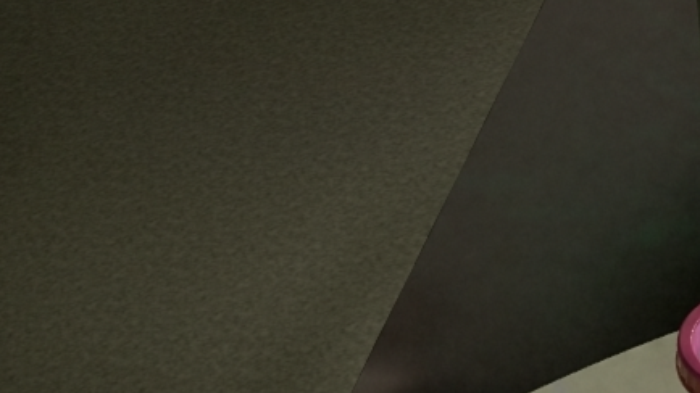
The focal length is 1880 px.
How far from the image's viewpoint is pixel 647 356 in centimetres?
61.6

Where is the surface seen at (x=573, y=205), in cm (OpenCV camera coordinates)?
(9.8, 0.4, 82.3)

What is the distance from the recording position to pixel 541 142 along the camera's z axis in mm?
870

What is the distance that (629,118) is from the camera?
34.38 inches

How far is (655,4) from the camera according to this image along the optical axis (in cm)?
95.9

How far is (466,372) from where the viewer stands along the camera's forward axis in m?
0.742

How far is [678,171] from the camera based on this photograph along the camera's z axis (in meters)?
0.830

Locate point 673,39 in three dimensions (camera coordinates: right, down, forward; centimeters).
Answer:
(16.1, -7.9, 92.6)

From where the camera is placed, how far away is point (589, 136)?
867 millimetres

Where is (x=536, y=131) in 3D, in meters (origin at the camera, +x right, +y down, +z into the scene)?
(0.087, -0.031, 0.879)

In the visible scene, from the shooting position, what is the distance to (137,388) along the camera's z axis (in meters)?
2.400

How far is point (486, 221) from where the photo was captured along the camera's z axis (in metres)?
0.825
